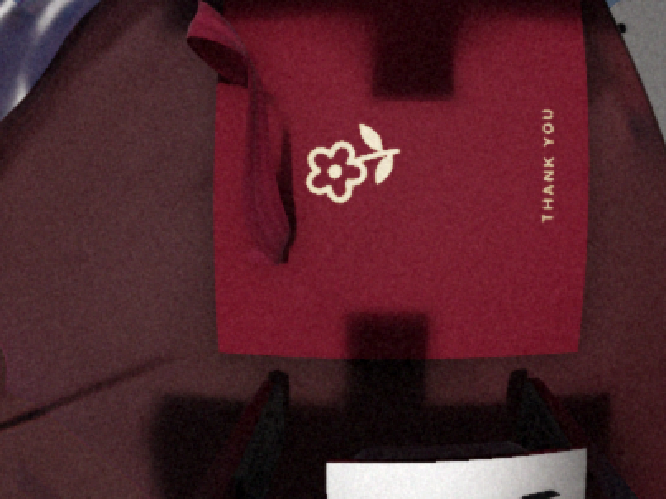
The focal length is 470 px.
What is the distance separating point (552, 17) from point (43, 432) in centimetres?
28.4

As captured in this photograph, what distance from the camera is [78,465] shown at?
7.45 inches

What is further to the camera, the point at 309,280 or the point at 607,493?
the point at 309,280

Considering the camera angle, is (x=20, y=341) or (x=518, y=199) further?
(x=20, y=341)

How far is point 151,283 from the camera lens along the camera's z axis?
0.173 metres

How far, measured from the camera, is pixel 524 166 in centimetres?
14.8

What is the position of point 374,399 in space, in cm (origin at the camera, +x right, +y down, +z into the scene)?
(1.5, 5.6, 16.9)

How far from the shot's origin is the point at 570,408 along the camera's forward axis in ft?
0.532

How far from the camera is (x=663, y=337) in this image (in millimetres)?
155

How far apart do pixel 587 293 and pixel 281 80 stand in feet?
0.443

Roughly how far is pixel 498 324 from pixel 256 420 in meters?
0.087

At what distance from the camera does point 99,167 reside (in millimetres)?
170

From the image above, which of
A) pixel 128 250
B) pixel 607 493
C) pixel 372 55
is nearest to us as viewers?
pixel 607 493

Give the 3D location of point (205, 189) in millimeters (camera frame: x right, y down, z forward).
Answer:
(-47, -21, 166)

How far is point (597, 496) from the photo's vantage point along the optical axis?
8.8 cm

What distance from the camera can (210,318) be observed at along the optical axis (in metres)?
0.172

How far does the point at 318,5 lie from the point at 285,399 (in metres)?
0.144

